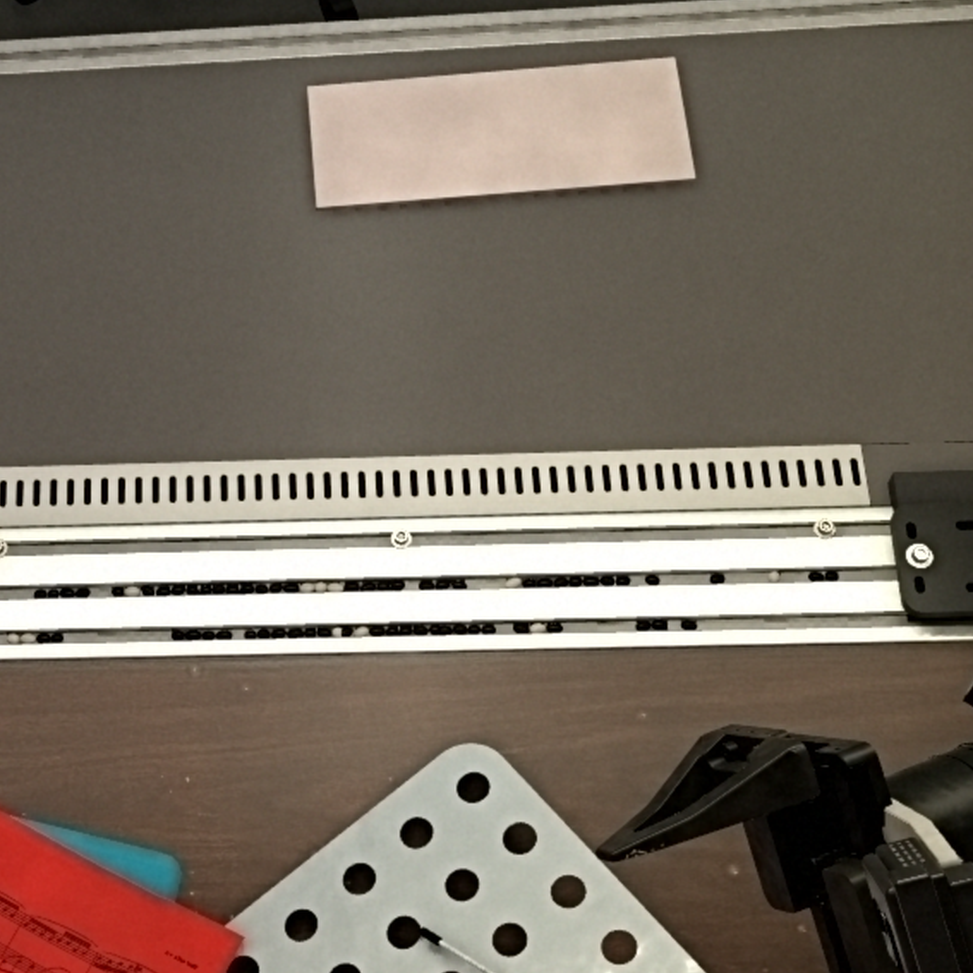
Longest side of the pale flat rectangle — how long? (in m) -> About 0.26m.
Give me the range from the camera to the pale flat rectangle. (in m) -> I'd say 1.51m.
